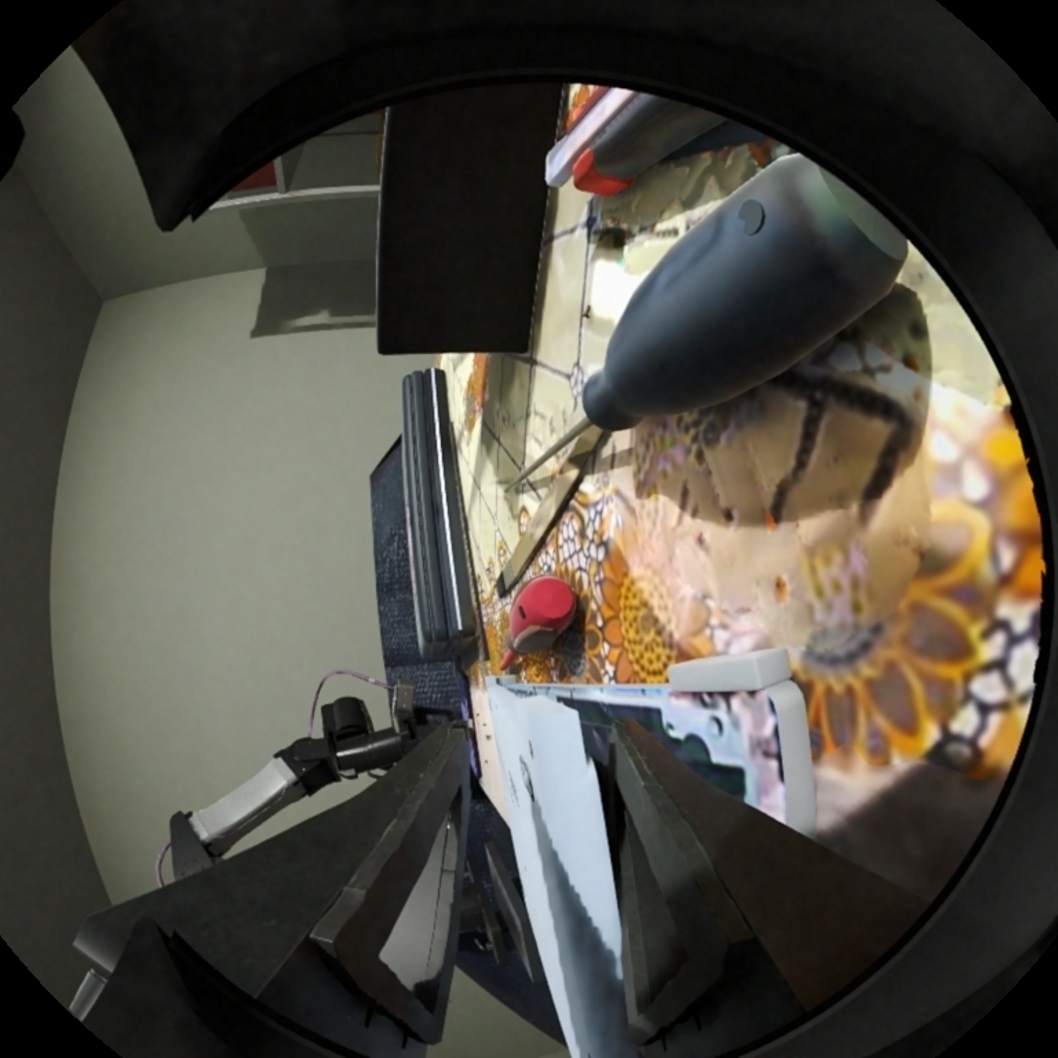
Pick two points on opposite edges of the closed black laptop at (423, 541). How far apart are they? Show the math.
True size ≈ 39.1 cm
Endpoints: (407, 374), (435, 659)
Size in pixels = √((435 - 407)² + (659 - 374)²) = 286 px
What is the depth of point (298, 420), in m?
1.717
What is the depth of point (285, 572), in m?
1.585
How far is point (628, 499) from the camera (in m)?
0.155
